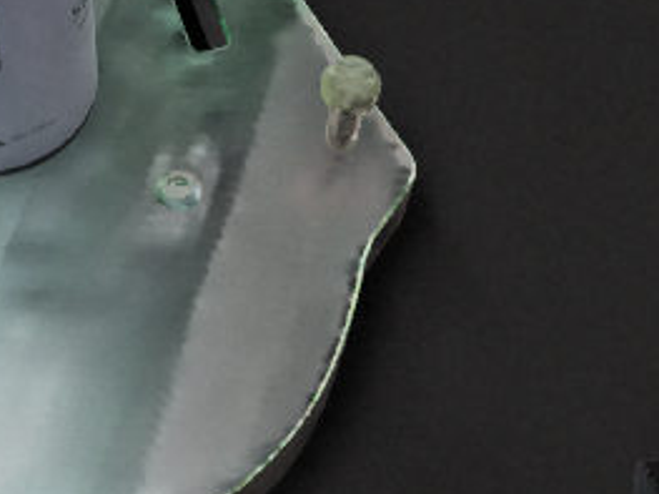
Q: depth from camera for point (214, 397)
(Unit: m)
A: 0.309 m
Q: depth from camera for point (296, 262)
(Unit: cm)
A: 32.7 cm
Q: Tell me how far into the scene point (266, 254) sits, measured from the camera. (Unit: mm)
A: 328 mm
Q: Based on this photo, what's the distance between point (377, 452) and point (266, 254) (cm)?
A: 5.0 cm
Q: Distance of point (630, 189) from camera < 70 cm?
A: yes
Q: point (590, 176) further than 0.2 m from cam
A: yes
